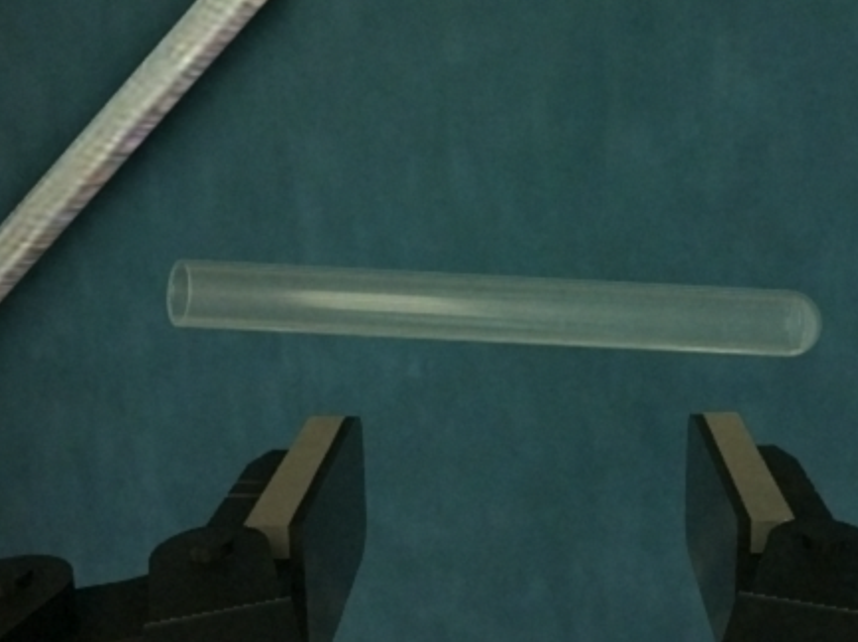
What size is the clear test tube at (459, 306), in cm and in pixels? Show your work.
Real size ≈ 19.8 cm
Edge pixels: (166, 292), (821, 325)
Size in the image = √((821 - 166)² + (325 - 292)²) = 656 px
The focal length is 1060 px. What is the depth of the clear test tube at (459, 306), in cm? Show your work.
Depth = focal length · real size / size in the image = 1060 · 19.8 / 656 = 32.0 cm
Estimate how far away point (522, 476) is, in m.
0.355
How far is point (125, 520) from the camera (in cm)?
35.4
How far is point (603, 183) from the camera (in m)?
0.334
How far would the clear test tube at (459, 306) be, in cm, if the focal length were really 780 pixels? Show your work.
Depth = focal length · real size / size in the image = 780 · 19.8 / 656 = 23.5 cm
